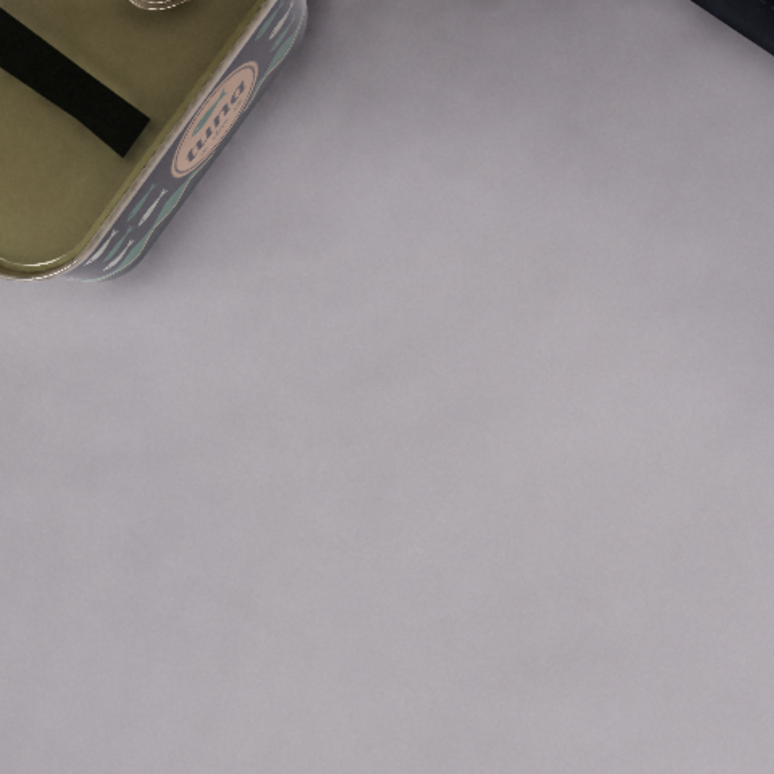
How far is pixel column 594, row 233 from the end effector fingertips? Around 6.6 inches.
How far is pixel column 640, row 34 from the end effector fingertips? Around 7.6 inches.
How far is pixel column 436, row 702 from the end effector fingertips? Around 6.4 inches.
